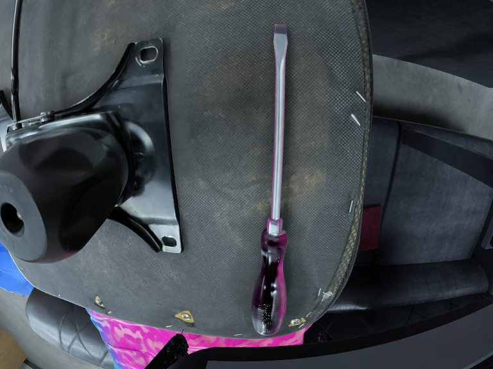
How far forward is the chair tilt mechanism located at 128,114, measured from the fingertips along where the gripper points, in cm? -> 10.4 cm.
Hey, is the screwdriver located at 268,320 within 5.7 cm of your fingertips right now? -> No.
Gripper needs to face the chair tilt mechanism located at 128,114. What's the shift across and up/down, in cm? -> Left by 9.1 cm, then up by 10.1 cm.
In this wrist-cam shot, should you move up or down to point straight at the point at 49,91? -> Up.
The gripper must shift which way to line up with the point at 200,104, left or right? -> Left.
camera image wise should i go up or down to be aiming at the point at 147,214 -> Up.
What's the depth of the point at 200,104 in this frame, in cm? -> 16.4 cm.
